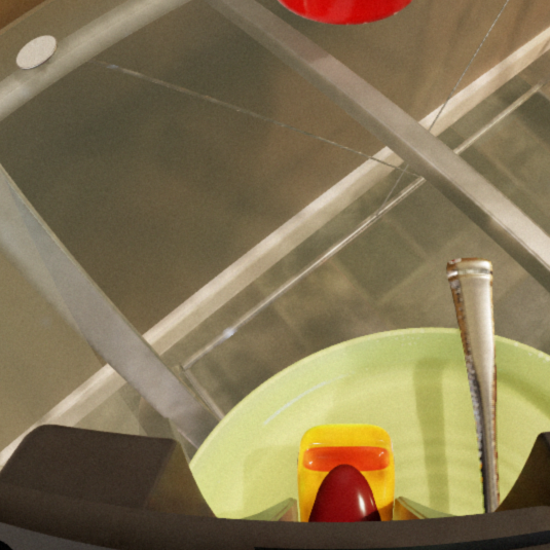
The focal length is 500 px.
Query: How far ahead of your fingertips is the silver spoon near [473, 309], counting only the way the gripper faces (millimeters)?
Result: 48 mm
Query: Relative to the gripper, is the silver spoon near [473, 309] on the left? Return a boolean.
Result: False
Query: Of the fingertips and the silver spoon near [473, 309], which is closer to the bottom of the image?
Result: The fingertips
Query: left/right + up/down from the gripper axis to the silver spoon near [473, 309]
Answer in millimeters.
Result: 48 mm to the right, 48 mm up
